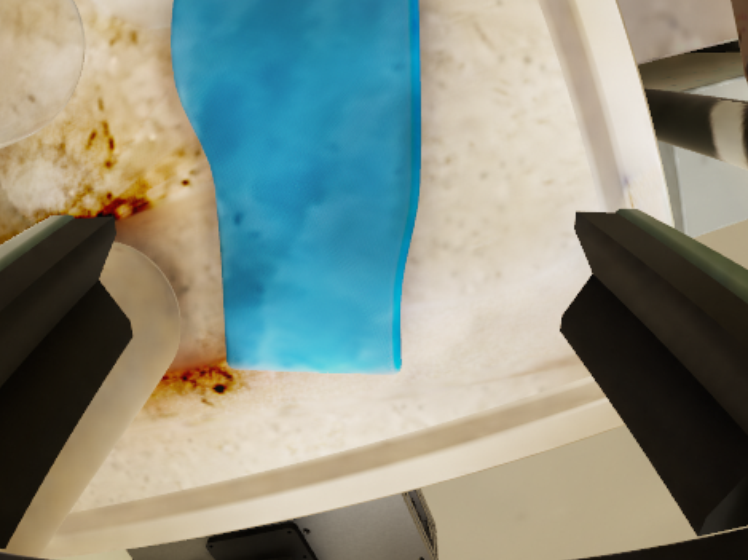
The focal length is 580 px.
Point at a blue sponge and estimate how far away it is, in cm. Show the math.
Location: (319, 174)
Opposite edges: (212, 173), (420, 173)
Apparent span = 420 - 212 = 208 px
Physical span ≈ 6.2 cm
Distance = focal length · physical span / apparent span = 580 · 6.2 / 208 = 17.3 cm
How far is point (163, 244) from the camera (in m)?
0.206
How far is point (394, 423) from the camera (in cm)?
23.0
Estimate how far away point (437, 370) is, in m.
0.220
